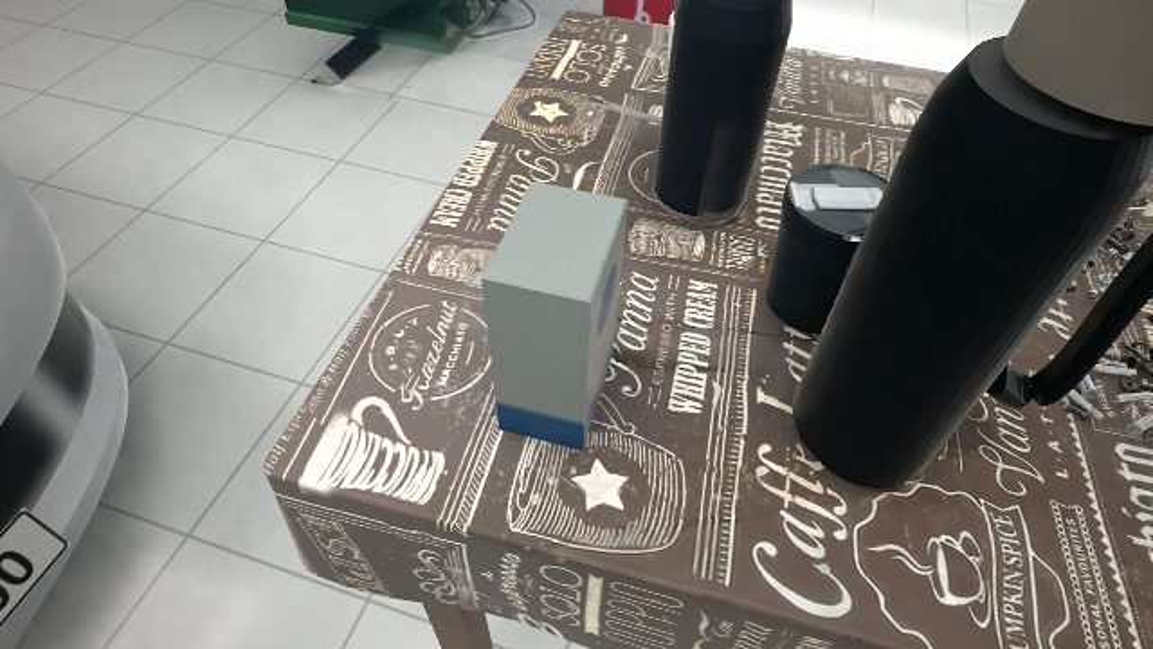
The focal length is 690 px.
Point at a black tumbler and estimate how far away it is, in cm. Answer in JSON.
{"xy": [710, 36], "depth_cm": 48.9}
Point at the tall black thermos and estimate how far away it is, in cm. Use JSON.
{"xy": [952, 249], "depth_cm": 30.4}
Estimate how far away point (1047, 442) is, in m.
0.48
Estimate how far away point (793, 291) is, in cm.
50.9
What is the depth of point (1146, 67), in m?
0.23
